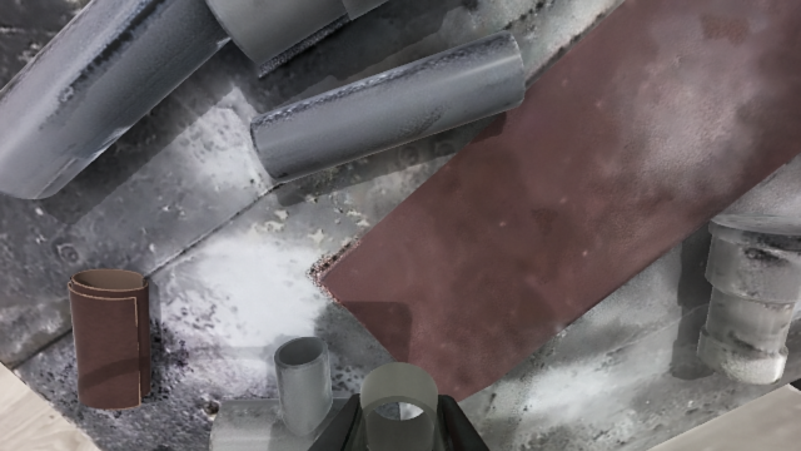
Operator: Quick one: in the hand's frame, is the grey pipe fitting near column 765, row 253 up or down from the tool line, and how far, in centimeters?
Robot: Approximately 2.8 cm up.
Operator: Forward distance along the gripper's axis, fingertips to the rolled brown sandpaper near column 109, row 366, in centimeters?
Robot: About 5.5 cm along the axis.
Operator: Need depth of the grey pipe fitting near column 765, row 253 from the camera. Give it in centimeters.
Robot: Looks like 13.0 cm.
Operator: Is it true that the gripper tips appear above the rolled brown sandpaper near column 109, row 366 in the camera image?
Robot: No.
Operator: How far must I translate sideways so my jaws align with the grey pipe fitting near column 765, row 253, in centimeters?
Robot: Roughly 13.9 cm right.
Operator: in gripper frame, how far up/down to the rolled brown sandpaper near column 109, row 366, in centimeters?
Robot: You'd move 2.8 cm down.
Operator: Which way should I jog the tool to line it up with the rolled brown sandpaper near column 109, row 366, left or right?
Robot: Left, I think.
